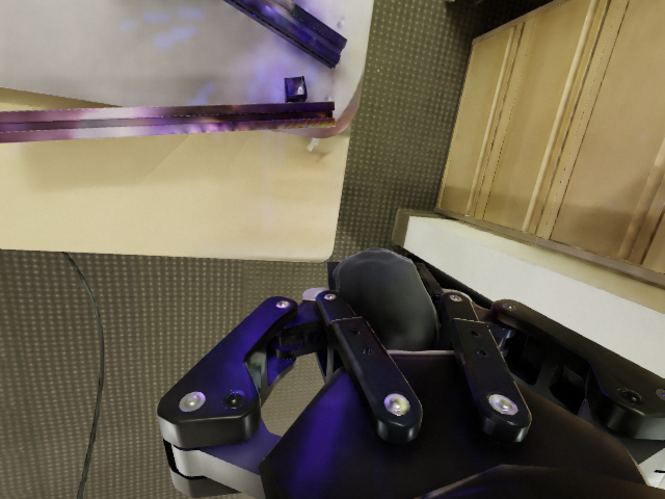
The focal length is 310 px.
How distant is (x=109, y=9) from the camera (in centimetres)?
27.6

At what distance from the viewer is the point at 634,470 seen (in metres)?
0.06

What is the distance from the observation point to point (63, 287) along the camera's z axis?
1.03 metres

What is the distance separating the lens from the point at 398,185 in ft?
4.08

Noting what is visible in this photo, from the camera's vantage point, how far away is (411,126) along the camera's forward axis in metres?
1.19

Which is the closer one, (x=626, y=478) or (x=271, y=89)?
(x=626, y=478)

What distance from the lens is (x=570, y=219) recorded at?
2.543 feet

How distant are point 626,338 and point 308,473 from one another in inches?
26.81

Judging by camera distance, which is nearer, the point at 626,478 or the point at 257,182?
the point at 626,478

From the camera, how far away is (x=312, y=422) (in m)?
0.07

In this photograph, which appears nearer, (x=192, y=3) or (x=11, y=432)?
(x=192, y=3)

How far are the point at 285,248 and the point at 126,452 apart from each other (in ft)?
4.79

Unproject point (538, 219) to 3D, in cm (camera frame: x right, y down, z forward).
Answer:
(57.8, -8.3, 85.9)

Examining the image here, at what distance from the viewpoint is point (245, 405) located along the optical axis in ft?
0.24

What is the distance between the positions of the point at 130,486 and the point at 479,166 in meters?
1.94

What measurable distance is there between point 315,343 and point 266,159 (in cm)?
28.6

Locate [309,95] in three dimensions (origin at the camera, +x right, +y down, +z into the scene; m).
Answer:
(-0.026, -0.171, 0.340)
